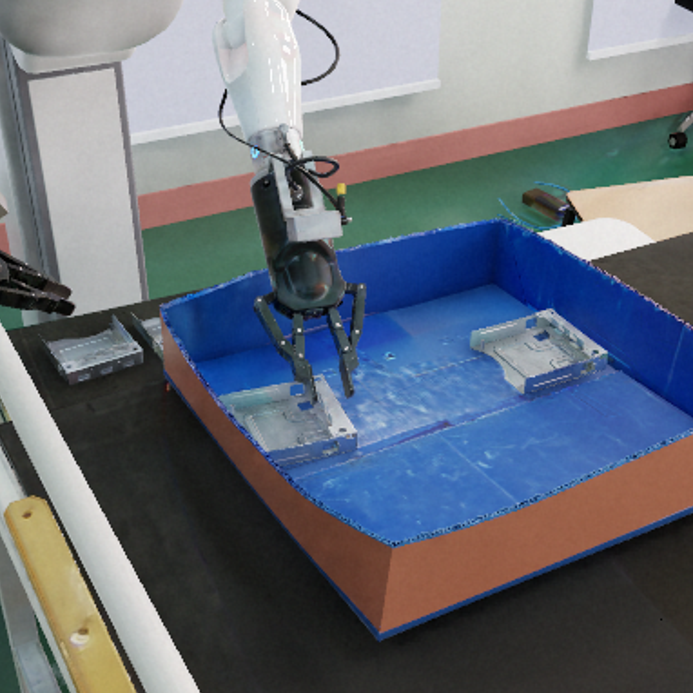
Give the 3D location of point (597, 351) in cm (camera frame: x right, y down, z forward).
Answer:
(28.0, 0.5, 130.4)

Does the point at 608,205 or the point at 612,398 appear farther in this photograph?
the point at 608,205

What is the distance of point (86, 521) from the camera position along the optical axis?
79.7 cm

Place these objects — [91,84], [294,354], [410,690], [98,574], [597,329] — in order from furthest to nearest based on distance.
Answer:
[91,84], [597,329], [294,354], [410,690], [98,574]

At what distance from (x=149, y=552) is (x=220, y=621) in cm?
11.1

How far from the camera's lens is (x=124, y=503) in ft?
3.790

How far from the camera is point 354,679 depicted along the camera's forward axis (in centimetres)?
97.8

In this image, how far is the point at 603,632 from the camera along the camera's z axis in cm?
102.0

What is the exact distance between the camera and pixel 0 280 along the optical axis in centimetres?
155.2

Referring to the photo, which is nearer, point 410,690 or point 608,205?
point 410,690

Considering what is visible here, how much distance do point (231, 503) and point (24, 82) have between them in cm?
110.2

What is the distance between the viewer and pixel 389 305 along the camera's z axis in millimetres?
1433

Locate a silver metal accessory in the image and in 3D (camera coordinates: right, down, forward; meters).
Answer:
[554, 365], at (0.233, 0.021, 1.317)

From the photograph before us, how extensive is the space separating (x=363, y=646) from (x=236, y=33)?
68.4cm

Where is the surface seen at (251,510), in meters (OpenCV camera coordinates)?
(-0.091, 0.159, 1.148)

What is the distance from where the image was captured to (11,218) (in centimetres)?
229.6

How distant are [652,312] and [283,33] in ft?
1.638

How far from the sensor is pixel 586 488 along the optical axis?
0.985 meters
